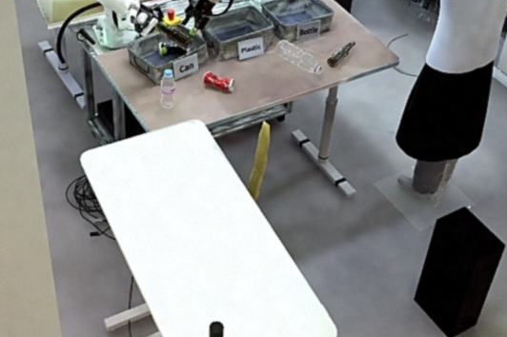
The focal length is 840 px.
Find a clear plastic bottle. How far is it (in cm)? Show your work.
Position in the image: (302, 58)
Endpoints: (277, 44), (322, 71)
Apparent size = √((322 − 277)² + (71 − 44)²) = 52 px
Real size ≈ 23.6 cm
Depth = focal length × real size / apparent size = 840 × 23.6 / 52 = 381.2 cm
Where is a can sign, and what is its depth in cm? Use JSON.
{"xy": [184, 64], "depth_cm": 349.4}
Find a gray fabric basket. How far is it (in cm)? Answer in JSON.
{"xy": [288, 9], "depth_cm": 397.2}
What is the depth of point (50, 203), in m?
4.056
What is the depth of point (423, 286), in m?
3.718
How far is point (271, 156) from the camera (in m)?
4.466
